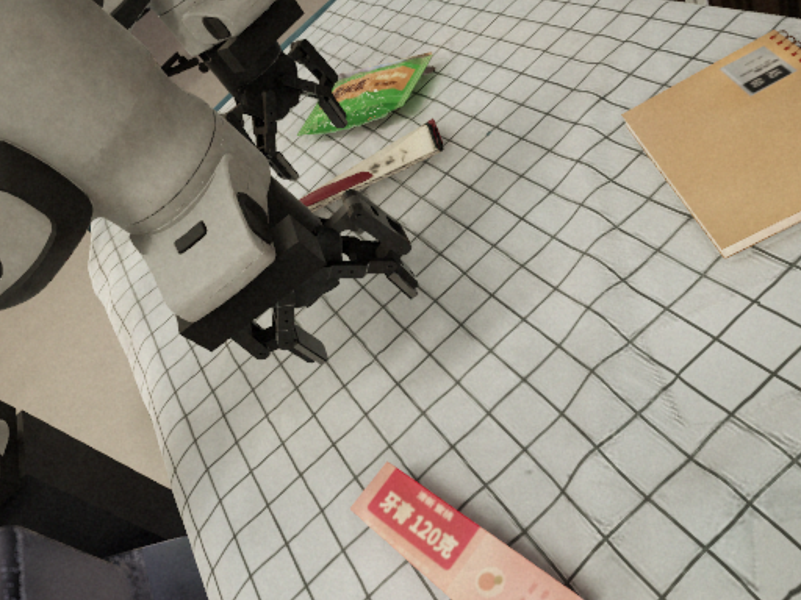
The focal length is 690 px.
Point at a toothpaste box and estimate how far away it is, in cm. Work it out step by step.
Position in the image: (418, 533)
Endpoints: (448, 596), (493, 536)
Span in the image = sqrt((493 - 448)^2 + (596 - 536)^2) = 75 px
Actual span ≈ 4.7 cm
Distance from the camera = focal length * actual span / span in the image = 690 * 4.7 / 75 = 43.2 cm
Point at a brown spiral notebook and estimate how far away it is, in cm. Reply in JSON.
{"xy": [754, 180], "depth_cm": 52.7}
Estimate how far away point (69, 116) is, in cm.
32.1
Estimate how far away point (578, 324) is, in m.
0.540
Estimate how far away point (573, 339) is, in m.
0.537
